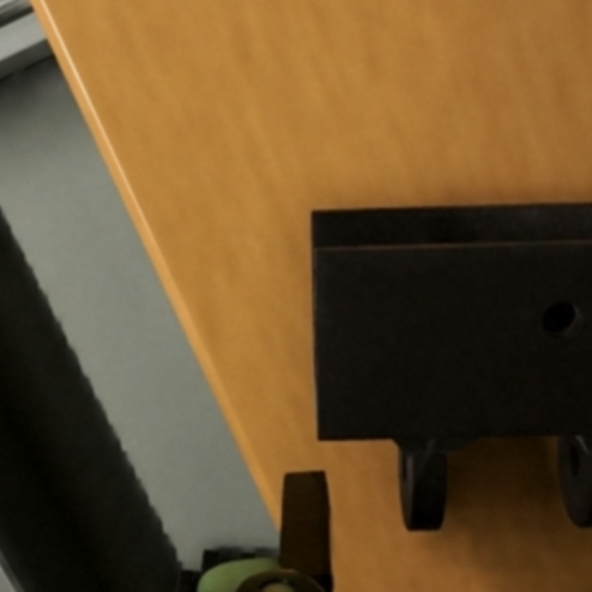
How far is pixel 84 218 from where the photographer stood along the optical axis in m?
0.421

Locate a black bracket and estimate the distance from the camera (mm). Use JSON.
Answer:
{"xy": [412, 287], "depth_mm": 144}

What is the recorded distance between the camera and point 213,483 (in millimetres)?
455

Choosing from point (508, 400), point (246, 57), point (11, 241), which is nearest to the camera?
point (508, 400)

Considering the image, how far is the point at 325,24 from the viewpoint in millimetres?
168

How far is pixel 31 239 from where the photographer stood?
42.3 centimetres

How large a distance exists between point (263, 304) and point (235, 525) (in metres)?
0.303

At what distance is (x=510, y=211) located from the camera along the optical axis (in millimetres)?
173

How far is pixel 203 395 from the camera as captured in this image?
0.443 m

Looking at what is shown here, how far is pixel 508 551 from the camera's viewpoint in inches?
7.70

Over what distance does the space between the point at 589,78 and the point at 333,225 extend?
51 millimetres

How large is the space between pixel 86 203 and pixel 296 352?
25.8 centimetres

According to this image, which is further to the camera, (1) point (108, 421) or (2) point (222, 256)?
(1) point (108, 421)

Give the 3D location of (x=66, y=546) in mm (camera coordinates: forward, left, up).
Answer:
(446, 112, -121)

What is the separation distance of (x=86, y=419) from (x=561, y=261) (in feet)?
1.117

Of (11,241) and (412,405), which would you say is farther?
(11,241)

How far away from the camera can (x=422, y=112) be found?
0.565 feet

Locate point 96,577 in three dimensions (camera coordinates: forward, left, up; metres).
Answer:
(0.466, 0.101, -0.143)
